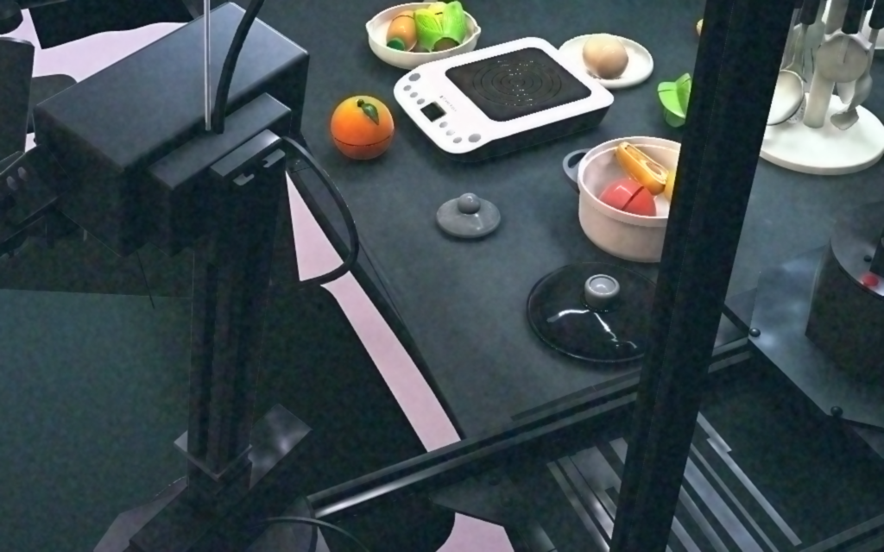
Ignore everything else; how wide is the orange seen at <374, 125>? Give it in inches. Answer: 2.3 inches
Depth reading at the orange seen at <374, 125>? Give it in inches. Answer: 37.8 inches
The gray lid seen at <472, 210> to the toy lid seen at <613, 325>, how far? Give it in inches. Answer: 6.9 inches
